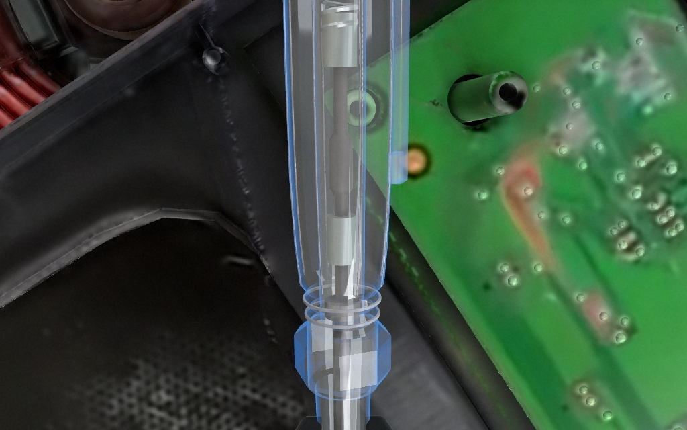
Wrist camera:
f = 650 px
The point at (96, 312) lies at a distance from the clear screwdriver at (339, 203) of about 2.6 inches.
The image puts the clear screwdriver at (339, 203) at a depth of 3.4 inches.
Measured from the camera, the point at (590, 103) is 4.6 inches away.
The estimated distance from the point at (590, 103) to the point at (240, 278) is 2.9 inches.
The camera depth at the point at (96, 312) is 5.0 inches.
